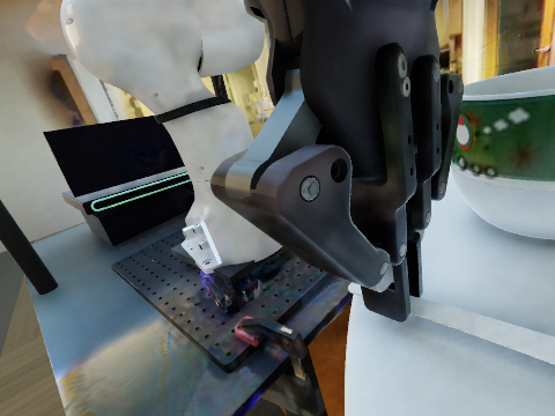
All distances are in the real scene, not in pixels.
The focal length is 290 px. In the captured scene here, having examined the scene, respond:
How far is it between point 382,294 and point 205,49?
0.380m

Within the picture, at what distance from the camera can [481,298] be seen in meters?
0.138

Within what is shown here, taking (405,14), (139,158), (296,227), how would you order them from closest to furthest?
(296,227) < (405,14) < (139,158)

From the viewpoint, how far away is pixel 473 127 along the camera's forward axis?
0.155 m

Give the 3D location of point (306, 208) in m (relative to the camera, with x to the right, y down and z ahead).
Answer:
(0.007, 0.000, 0.062)

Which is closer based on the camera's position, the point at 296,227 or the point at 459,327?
the point at 296,227

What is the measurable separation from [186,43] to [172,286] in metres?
0.382

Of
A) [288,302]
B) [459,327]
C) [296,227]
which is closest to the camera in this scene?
[296,227]

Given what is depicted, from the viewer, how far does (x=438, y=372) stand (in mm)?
112

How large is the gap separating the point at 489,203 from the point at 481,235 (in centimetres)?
2.9

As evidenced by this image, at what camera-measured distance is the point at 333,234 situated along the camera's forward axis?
0.070m

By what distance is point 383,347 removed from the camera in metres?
0.130

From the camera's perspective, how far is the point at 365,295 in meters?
0.135

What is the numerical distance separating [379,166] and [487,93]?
191mm

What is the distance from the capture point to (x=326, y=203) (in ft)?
0.212

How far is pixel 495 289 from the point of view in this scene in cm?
14.0

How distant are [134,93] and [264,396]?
0.447 metres

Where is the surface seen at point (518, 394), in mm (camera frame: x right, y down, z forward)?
(87, 67, 96)

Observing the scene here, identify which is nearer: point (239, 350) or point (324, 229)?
point (324, 229)

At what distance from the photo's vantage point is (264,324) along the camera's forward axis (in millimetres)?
340

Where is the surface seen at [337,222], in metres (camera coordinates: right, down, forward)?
(0.015, 0.003, 0.069)

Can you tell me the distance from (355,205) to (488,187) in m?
0.111

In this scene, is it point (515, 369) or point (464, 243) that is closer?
point (515, 369)
